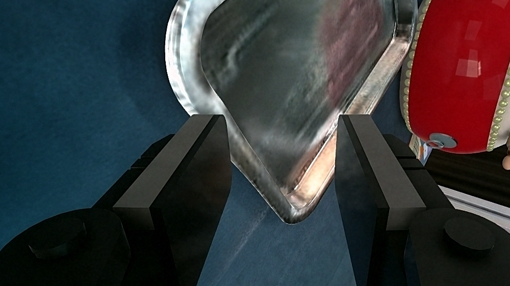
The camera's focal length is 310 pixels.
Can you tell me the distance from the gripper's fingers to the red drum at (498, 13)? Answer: ~320 millimeters.
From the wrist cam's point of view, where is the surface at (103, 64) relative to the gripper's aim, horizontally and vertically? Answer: 68 millimeters to the left, 12 millimeters up.
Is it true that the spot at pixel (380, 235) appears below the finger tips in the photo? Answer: Yes.
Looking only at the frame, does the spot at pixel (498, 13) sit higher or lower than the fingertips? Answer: Higher.
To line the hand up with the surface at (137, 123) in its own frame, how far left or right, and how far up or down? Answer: 64 millimeters to the left, 14 millimeters down.
